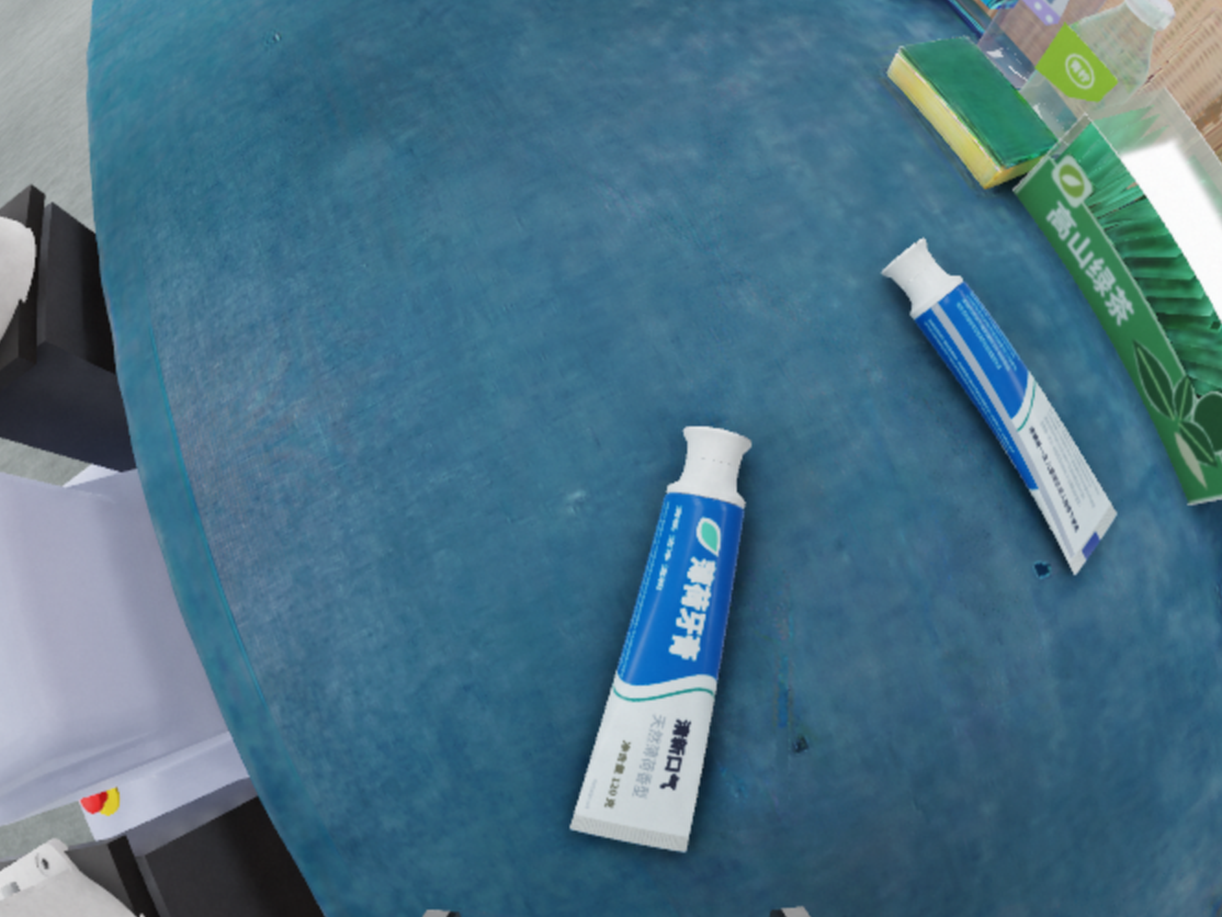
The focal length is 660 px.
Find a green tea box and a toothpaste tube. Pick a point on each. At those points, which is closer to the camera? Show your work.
Green tea box: pixel (1108, 175), depth ~ 25.3 cm
Toothpaste tube: pixel (678, 614), depth ~ 28.8 cm
Compare the depths: 25.3 < 28.8
Closer: green tea box
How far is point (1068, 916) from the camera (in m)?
0.302
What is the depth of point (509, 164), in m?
0.336
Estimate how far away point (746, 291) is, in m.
0.329
